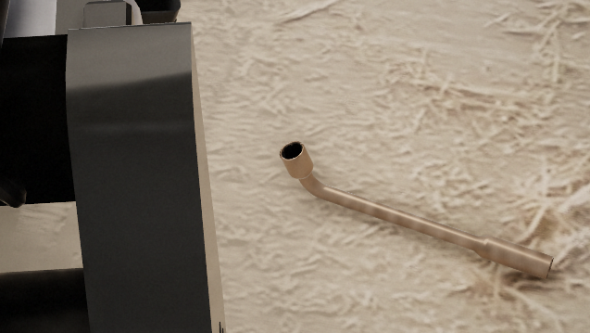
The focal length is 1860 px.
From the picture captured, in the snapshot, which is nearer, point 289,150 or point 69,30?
point 69,30

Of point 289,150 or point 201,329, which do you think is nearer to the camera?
point 201,329

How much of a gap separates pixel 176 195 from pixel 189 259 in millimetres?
15

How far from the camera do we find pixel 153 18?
2.320 ft

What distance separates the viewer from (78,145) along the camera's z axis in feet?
1.252

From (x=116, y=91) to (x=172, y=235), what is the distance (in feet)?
0.108

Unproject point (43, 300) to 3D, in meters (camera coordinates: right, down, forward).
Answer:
(-0.057, 0.030, 0.422)

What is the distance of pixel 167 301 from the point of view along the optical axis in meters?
0.396

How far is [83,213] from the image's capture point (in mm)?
387

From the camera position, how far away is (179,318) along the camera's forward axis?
1.304 feet

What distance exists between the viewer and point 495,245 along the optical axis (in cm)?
84.9

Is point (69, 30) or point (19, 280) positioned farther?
point (19, 280)

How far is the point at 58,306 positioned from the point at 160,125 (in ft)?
0.203

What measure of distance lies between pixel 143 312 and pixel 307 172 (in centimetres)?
46.5

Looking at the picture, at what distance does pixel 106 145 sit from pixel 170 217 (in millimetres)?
21

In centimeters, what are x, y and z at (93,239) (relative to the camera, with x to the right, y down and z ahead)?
(-4.2, 1.5, 39.0)

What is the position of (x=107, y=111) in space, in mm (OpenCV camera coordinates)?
(-38, -11, 380)

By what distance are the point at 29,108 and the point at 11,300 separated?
0.045 m

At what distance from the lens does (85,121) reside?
380mm

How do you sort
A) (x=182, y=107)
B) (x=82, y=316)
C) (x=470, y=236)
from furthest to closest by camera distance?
(x=470, y=236) > (x=82, y=316) > (x=182, y=107)

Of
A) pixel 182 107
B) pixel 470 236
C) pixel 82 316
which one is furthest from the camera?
pixel 470 236

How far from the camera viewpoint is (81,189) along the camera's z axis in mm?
385

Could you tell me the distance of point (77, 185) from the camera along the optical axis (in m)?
0.385
